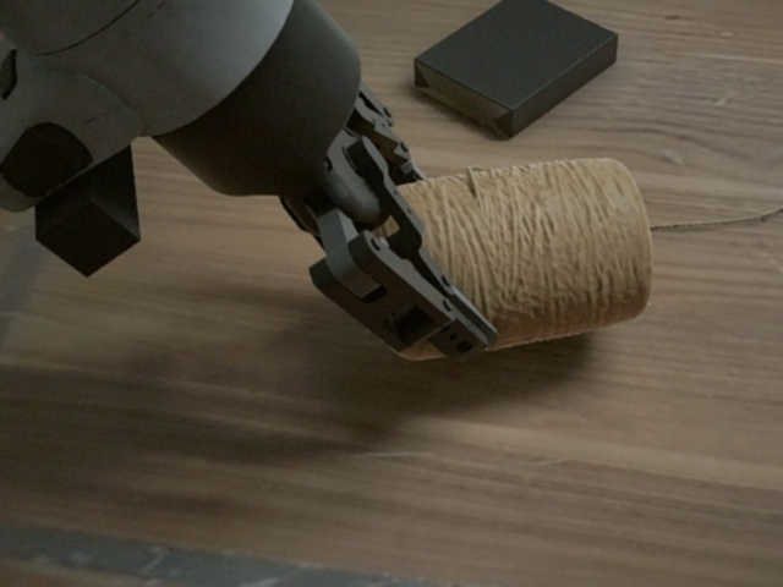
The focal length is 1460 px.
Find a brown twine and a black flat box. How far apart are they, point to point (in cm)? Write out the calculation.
Brown twine: at (525, 259), depth ≈ 57.3 cm
Black flat box: at (524, 47), depth ≈ 76.7 cm
Difference across the image ≈ 11.7 cm
Depth difference = 76.7 - 57.3 = 19.4 cm
Straight-line distance = √(difference across the image² + depth difference²) = √(11.7² + 19.4²) = 22.7 cm
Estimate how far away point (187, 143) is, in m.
0.495
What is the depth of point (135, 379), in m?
0.635
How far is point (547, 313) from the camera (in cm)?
58.3
